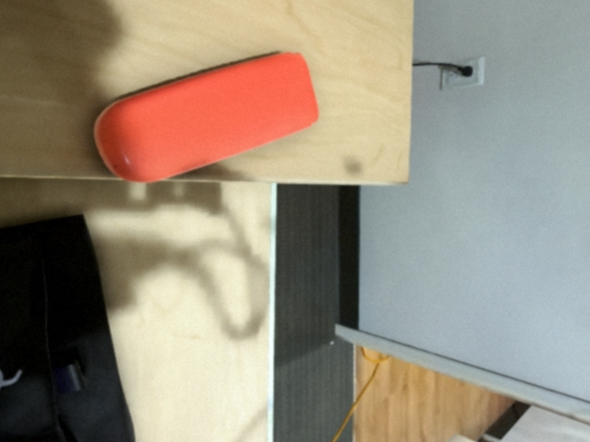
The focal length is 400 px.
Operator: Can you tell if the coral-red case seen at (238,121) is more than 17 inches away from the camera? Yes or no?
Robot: no
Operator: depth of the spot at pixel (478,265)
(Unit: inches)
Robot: 40.5
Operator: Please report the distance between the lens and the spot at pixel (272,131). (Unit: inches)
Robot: 8.4
